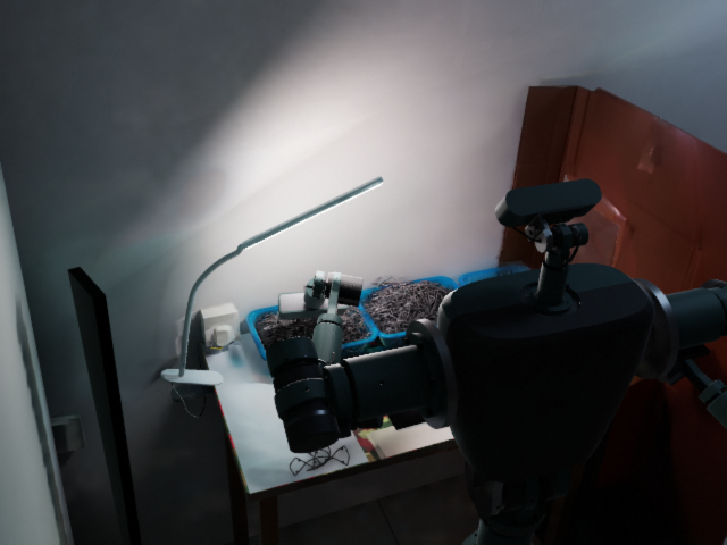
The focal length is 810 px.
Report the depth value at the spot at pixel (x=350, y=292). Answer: ~1.7 m
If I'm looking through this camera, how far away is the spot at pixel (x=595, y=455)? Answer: ~2.0 m
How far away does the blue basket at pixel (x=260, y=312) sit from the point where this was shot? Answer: ~2.0 m
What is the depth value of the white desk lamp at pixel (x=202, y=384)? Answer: ~1.9 m
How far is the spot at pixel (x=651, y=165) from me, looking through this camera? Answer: ~1.8 m
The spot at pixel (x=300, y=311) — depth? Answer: ~1.8 m
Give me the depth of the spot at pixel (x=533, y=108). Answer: ~2.0 m
